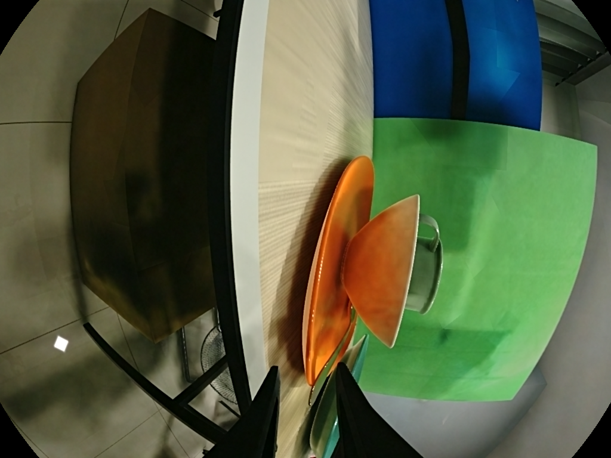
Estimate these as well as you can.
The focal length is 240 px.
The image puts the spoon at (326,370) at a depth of 17.2 cm.
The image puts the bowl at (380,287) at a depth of 18.9 cm.
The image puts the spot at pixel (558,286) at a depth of 29.6 cm.
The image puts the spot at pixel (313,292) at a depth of 12.6 cm.
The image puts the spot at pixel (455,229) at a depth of 36.9 cm.
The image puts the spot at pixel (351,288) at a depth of 23.0 cm.
